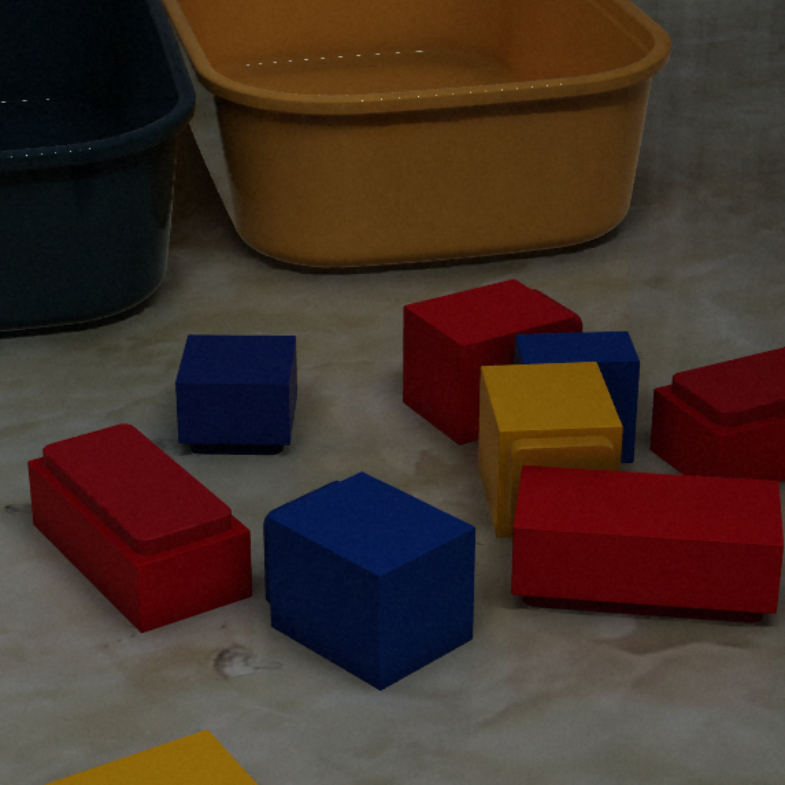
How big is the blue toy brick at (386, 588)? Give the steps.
True span ≈ 5.6 cm
Edges: (263, 528), (472, 630)
Span in pixels = √((472 - 263)² + (630 - 528)²) = 233 px
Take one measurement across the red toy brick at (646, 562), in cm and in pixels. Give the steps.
True span ≈ 3.7 cm
Edges: (643, 614), (652, 472)
Span in pixels = √((652 - 643)² + (614 - 472)²) = 142 px
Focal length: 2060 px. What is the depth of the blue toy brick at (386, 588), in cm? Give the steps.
Depth = focal length · true span / span in pixels = 2060 · 5.6 / 233 = 49.5 cm
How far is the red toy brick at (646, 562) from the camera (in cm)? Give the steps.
Depth = focal length · true span / span in pixels = 2060 · 3.7 / 142 = 53.7 cm
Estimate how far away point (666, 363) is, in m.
0.630
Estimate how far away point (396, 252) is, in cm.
69.1
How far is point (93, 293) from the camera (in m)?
0.653
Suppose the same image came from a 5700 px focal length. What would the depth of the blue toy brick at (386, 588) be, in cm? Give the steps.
Depth = focal length · true span / span in pixels = 5700 · 5.6 / 233 = 137.0 cm
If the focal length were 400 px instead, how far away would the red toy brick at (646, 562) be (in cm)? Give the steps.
Depth = focal length · true span / span in pixels = 400 · 3.7 / 142 = 10.4 cm
